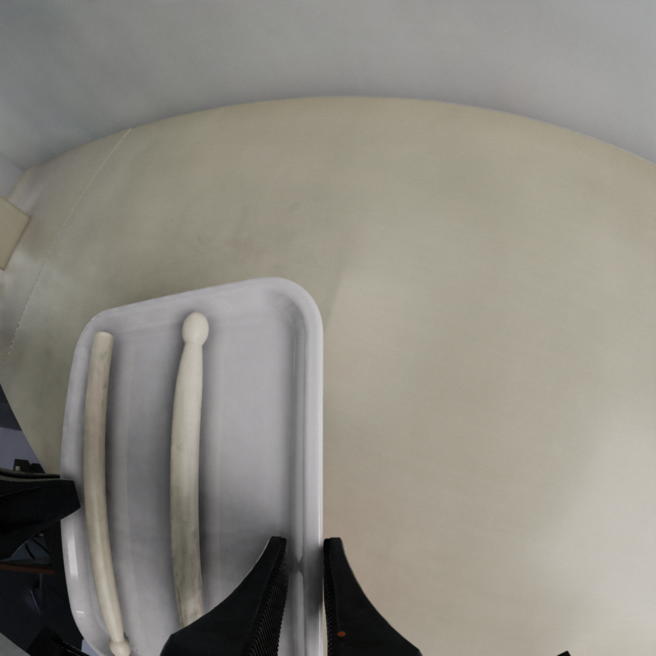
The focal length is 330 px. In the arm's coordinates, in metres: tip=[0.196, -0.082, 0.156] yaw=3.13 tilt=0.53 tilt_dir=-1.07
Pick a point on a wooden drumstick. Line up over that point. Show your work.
Wooden drumstick: pixel (99, 511)
Going straight down, the gripper lands at: (360, 500)
Error right in the image: about -0.130 m
Error up in the image: about -0.005 m
Image right, in the arm's axes = (cos(yaw), sin(yaw)) = (cos(3.13), sin(3.13)) = (-1.000, 0.012)
Image up, in the arm's axes = (-sin(yaw), cos(yaw)) = (-0.012, -1.000)
Move = error right * image right + error up * image up = -0.130 * (-1.000, 0.012) + (-0.005) * (-0.012, -1.000) = (0.130, 0.003) m
Goal = tip + move = (0.196, -0.082) + (0.130, 0.003) = (0.326, -0.079) m
Length of the move = sqrt(0.130^2 + 0.003^2) = 0.130 m
Already lined up (within 0.02 m)? 0.130 >= 0.02, so no
